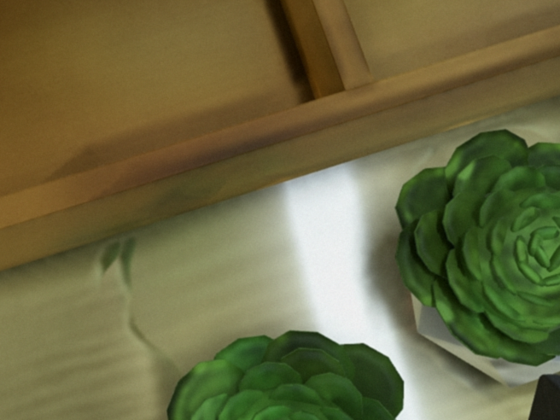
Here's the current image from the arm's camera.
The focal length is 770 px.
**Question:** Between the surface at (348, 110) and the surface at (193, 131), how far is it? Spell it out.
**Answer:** Six centimetres.

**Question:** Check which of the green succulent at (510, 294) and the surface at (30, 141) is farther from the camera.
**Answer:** The surface at (30, 141).

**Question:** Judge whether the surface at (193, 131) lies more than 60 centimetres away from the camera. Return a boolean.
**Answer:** False

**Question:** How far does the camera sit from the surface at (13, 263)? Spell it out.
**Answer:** Twenty-three centimetres.

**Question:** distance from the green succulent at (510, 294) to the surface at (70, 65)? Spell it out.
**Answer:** Sixteen centimetres.

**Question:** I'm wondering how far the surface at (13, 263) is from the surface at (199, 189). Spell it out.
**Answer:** Six centimetres.

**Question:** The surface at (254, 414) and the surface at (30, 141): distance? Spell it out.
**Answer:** Twelve centimetres.

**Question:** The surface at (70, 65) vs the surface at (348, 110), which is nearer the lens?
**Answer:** The surface at (348, 110).

